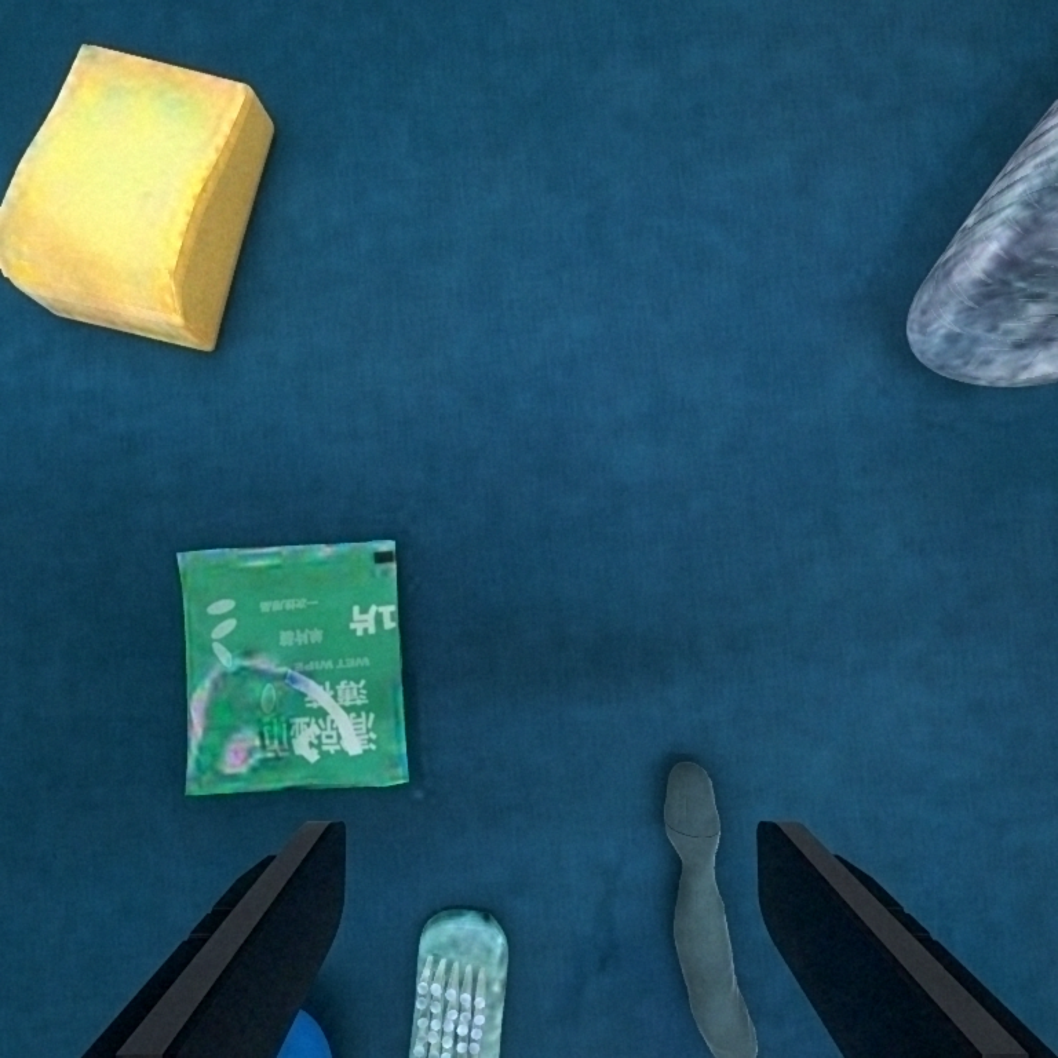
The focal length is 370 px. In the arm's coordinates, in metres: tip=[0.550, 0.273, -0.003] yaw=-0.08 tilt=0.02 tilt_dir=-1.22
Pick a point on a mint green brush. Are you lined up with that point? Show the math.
Mint green brush: pixel (451, 991)
Spot straight below the gripper: (538, 699)
Error right in the picture ≈ -0.033 m
Error up in the picture ≈ -0.099 m
Picture right, in the arm's axes = (cos(yaw), sin(yaw)) = (cos(-0.08), sin(-0.08)) = (0.997, -0.080)
Picture up, in the arm's axes = (-sin(yaw), cos(yaw)) = (0.080, 0.997)
Move = error right × picture right + error up × picture up = -0.033 × (0.997, -0.080) + (-0.099) × (0.080, 0.997) = (-0.041, -0.096) m
Target = tip + move = (0.550, 0.273) + (-0.041, -0.096) = (0.509, 0.177) m
Distance to move = √((-0.041)² + (-0.096)²) = 0.104 m
Lined up (within 0.02 m)? 0.104 ≥ 0.02, so no
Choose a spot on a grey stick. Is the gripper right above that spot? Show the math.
Grey stick: pixel (701, 974)
Spot straight below the gripper: (538, 699)
Error right in the picture ≈ 0.060 m
Error up in the picture ≈ -0.094 m
Picture right, in the arm's axes = (cos(yaw), sin(yaw)) = (cos(-0.08), sin(-0.08)) = (0.997, -0.080)
Picture up, in the arm's axes = (-sin(yaw), cos(yaw)) = (0.080, 0.997)
Move = error right × picture right + error up × picture up = 0.060 × (0.997, -0.080) + (-0.094) × (0.080, 0.997) = (0.052, -0.099) m
Target = tip + move = (0.550, 0.273) + (0.052, -0.099) = (0.602, 0.174) m
Distance to move = √(0.052² + (-0.099)²) = 0.112 m
Lined up (within 0.02 m)? 0.112 ≥ 0.02, so no
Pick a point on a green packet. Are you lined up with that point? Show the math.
Green packet: pixel (313, 646)
Spot straight below the gripper: (538, 699)
Error right in the picture ≈ -0.091 m
Error up in the picture ≈ 0.024 m
Picture right, in the arm's axes = (cos(yaw), sin(yaw)) = (cos(-0.08), sin(-0.08)) = (0.997, -0.080)
Picture up, in the arm's axes = (-sin(yaw), cos(yaw)) = (0.080, 0.997)
Move = error right × picture right + error up × picture up = -0.091 × (0.997, -0.080) + 0.024 × (0.080, 0.997) = (-0.089, 0.031) m
Target = tip + move = (0.550, 0.273) + (-0.089, 0.031) = (0.461, 0.304) m
Distance to move = √((-0.089)² + 0.031²) = 0.094 m
Lined up (within 0.02 m)? 0.094 ≥ 0.02, so no
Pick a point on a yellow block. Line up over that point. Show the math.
Yellow block: pixel (167, 141)
Spot straight below the gripper: (538, 699)
Error right in the picture ≈ -0.141 m
Error up in the picture ≈ 0.218 m
Picture right, in the arm's axes = (cos(yaw), sin(yaw)) = (cos(-0.08), sin(-0.08)) = (0.997, -0.080)
Picture up, in the arm's axes = (-sin(yaw), cos(yaw)) = (0.080, 0.997)
Move = error right × picture right + error up × picture up = -0.141 × (0.997, -0.080) + 0.218 × (0.080, 0.997) = (-0.123, 0.229) m
Target = tip + move = (0.550, 0.273) + (-0.123, 0.229) = (0.427, 0.502) m
Distance to move = √((-0.123)² + 0.229²) = 0.260 m
Lined up to begin with (within 0.02 m)? 0.260 ≥ 0.02, so no
